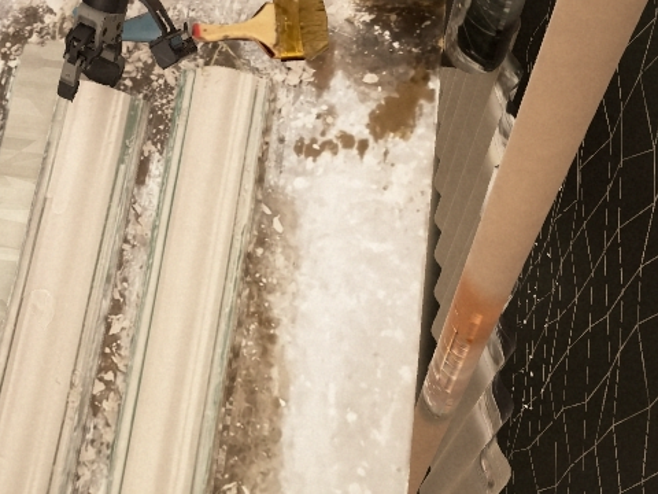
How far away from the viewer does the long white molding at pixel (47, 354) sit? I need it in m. 1.39
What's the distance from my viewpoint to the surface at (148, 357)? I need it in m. 1.39
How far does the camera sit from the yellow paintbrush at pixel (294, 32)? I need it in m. 1.57
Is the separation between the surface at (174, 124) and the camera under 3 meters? yes
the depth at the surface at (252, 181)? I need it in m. 1.49
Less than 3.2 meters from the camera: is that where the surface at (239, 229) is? yes
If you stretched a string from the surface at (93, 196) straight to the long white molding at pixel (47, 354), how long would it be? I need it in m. 0.21
